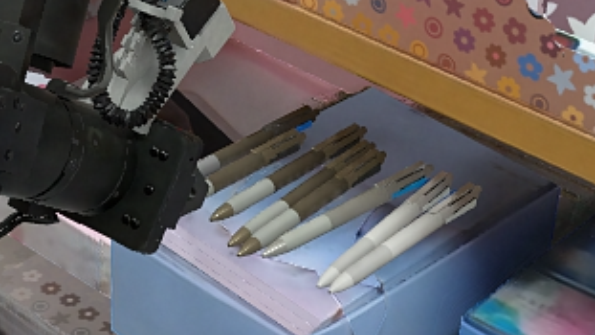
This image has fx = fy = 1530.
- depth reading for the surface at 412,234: 0.88 meters
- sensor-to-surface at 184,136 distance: 0.79 meters
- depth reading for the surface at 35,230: 1.01 meters
